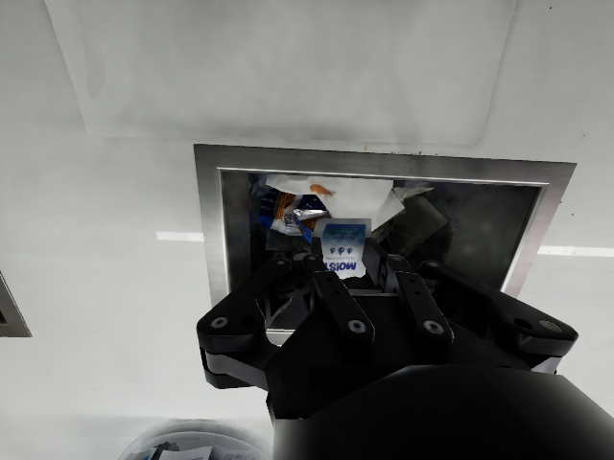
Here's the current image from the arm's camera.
the surface at (86, 168) vs the surface at (221, 380), which is further away
A) the surface at (86, 168) B) the surface at (221, 380)
A
Based on this photo, what's the distance between the surface at (159, 159) and the surface at (86, 168)?
A) 2.2 inches B) 3.2 inches
A
Quick one: depth of the surface at (159, 159)?
A) 2.7 inches B) 5.9 inches
B
is the surface at (228, 211) more distant from the lens than the surface at (290, 308)
A) No B) Yes
A
At what distance from the camera does the surface at (218, 9) appear?
A) 2.1 inches B) 4.7 inches
B
